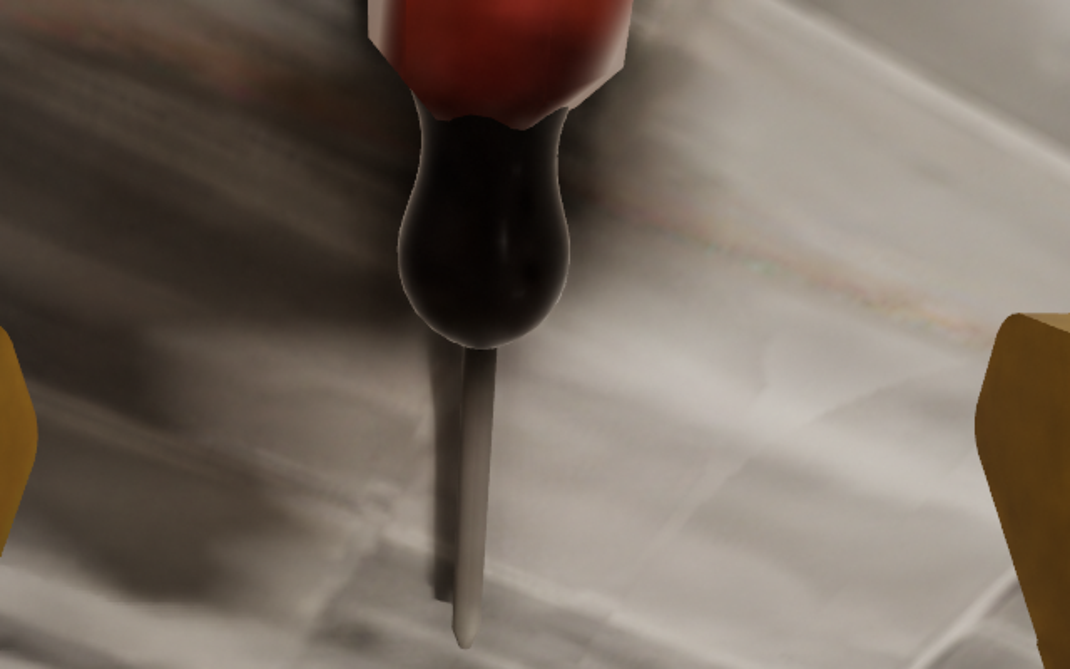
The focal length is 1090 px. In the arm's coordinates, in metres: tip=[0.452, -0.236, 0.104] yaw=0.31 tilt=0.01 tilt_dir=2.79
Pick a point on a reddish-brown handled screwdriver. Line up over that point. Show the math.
Reddish-brown handled screwdriver: pixel (482, 144)
Going straight down, the gripper lands at: (522, 121)
Error right in the image: about -0.007 m
Error up in the image: about -0.004 m
Image right, in the arm's axes = (cos(yaw), sin(yaw)) = (cos(0.31), sin(0.31)) = (0.952, 0.305)
Image up, in the arm's axes = (-sin(yaw), cos(yaw)) = (-0.305, 0.952)
Move = error right * image right + error up * image up = -0.007 * (0.952, 0.305) + (-0.004) * (-0.305, 0.952) = (-0.005, -0.006) m
Target = tip + move = (0.452, -0.236) + (-0.005, -0.006) = (0.447, -0.242) m
Distance to move = sqrt((-0.005)^2 + (-0.006)^2) = 0.008 m
Lined up to begin with (within 0.02 m)? 0.008 < 0.02, so yes
